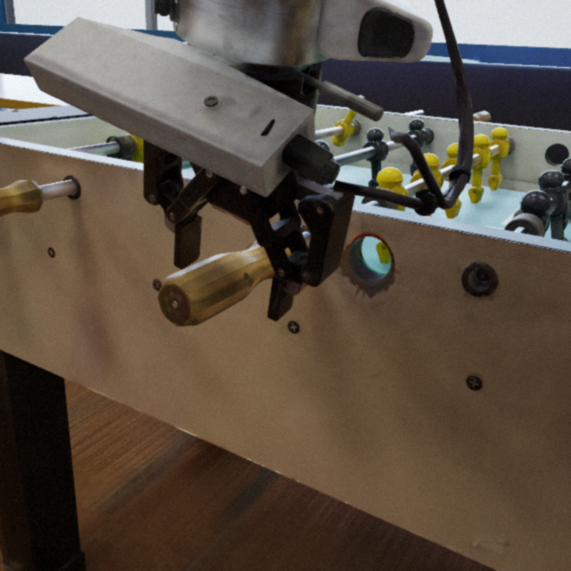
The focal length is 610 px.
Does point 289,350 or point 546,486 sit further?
point 289,350

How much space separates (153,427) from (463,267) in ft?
4.41

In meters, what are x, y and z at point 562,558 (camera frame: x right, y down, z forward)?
(0.224, 0.221, 0.497)

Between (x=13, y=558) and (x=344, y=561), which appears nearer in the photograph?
(x=13, y=558)

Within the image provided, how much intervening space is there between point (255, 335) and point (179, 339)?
0.10m

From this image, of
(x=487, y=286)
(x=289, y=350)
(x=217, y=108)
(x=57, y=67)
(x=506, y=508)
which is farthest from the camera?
(x=289, y=350)

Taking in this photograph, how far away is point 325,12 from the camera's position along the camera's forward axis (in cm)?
28.6

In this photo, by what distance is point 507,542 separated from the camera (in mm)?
520

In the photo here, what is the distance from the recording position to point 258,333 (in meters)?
0.60

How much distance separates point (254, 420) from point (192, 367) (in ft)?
0.29

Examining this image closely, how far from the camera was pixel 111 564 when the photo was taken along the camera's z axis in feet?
4.01

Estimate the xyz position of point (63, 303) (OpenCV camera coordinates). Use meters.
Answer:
(-0.270, 0.022, 0.749)

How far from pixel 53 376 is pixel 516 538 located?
29.47 inches

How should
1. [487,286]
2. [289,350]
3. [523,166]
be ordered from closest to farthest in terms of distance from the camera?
[487,286]
[289,350]
[523,166]

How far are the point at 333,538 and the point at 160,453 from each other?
0.50 meters

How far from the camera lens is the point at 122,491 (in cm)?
142.0

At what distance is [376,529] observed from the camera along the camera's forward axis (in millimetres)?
1343

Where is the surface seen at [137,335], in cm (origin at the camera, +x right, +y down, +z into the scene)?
(-16.7, 5.7, 69.4)

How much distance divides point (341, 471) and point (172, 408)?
0.703 feet

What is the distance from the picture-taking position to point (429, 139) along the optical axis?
1.15 m

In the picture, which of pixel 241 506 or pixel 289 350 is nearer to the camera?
pixel 289 350

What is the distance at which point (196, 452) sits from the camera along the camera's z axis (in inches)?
61.52

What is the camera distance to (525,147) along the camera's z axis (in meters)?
1.08
